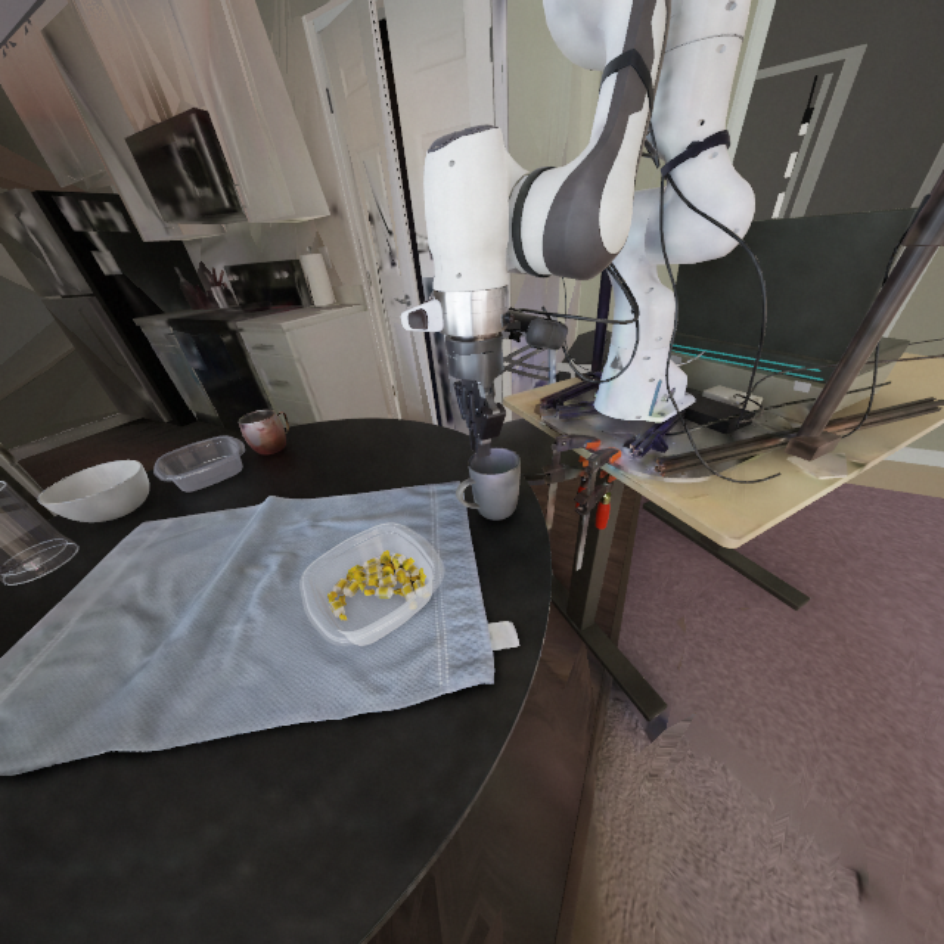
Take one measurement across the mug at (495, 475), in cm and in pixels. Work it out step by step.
True span ≈ 12.4 cm
Edges: (480, 513), (507, 449)
Apparent span = √((507 - 480)² + (513 - 449)²) = 69 px
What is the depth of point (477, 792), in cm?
31.0
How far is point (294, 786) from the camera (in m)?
0.323
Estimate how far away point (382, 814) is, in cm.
30.1
